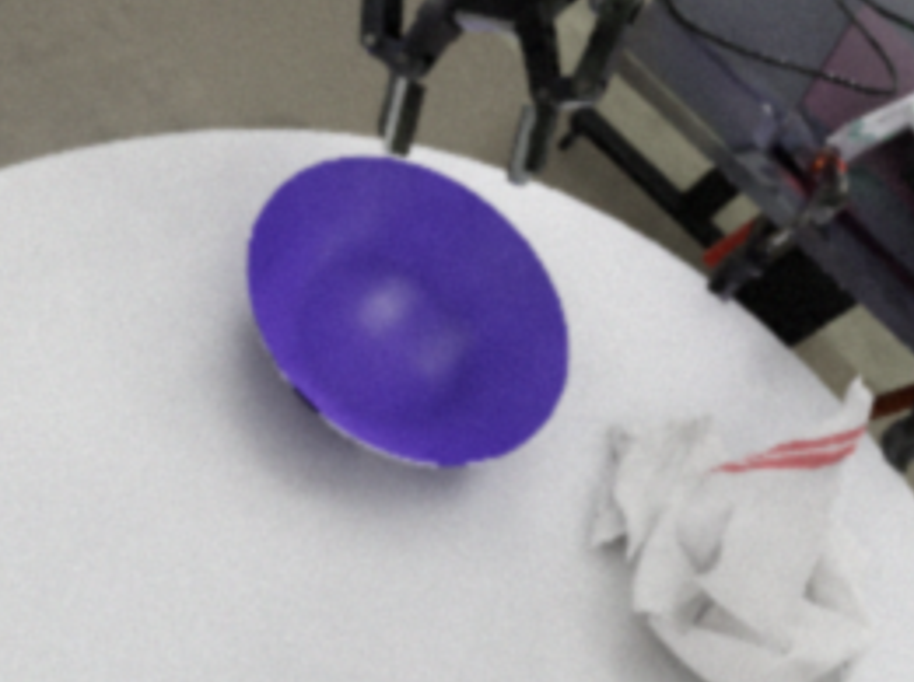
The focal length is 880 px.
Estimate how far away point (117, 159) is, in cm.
50.5
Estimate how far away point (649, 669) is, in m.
0.503
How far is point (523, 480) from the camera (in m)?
0.530
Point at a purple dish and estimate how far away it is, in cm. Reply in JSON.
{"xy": [478, 361], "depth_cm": 54.9}
